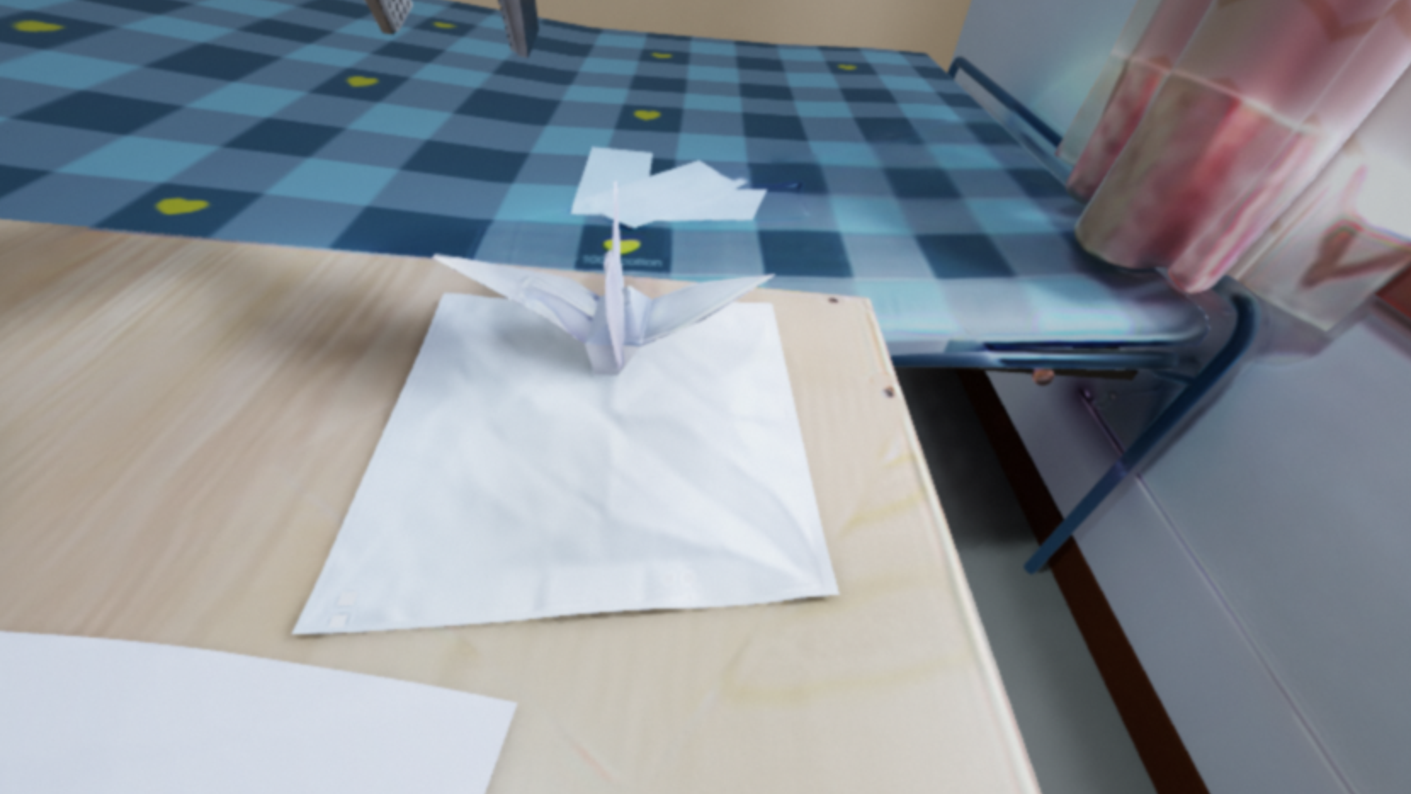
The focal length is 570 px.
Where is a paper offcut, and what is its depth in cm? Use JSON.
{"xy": [668, 201], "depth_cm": 75.3}
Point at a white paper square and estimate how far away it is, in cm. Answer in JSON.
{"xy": [495, 487], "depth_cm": 26.3}
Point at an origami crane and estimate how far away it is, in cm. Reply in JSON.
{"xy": [641, 317], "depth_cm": 32.1}
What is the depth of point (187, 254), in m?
0.347
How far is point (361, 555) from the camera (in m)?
0.230
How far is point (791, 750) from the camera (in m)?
0.206
